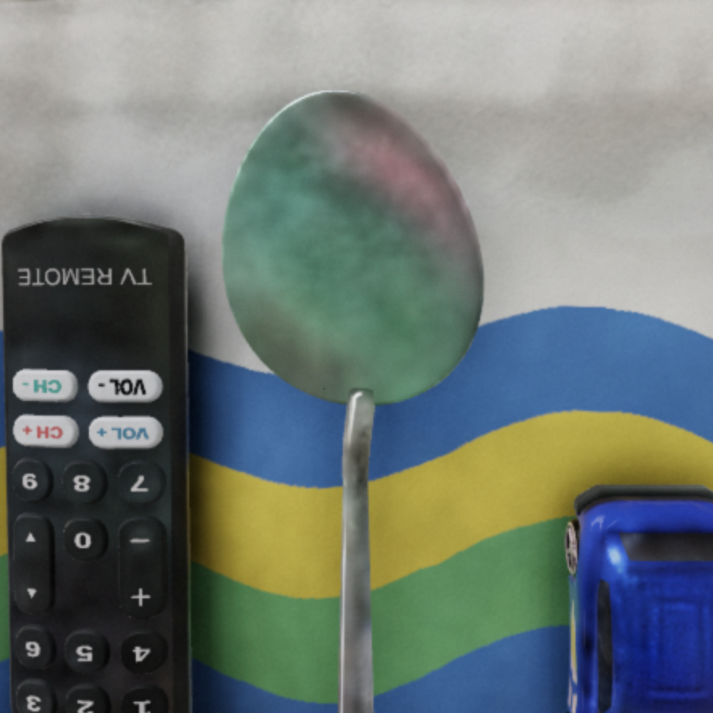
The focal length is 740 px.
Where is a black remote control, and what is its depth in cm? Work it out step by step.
Position in the image: (110, 417)
Edge pixels: (8, 588), (190, 586)
Apparent size = √((190 − 8)² + (588 − 586)²) = 182 px
Real size ≈ 3.6 cm
Distance from the camera = focal length × real size / apparent size = 740 × 3.6 / 182 = 14.6 cm
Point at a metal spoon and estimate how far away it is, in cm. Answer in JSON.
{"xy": [330, 215], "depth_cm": 10.7}
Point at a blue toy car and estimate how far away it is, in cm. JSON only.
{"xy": [683, 576], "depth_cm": 13.2}
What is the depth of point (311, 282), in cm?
11.1
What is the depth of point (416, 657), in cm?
15.6
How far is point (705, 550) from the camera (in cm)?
13.4
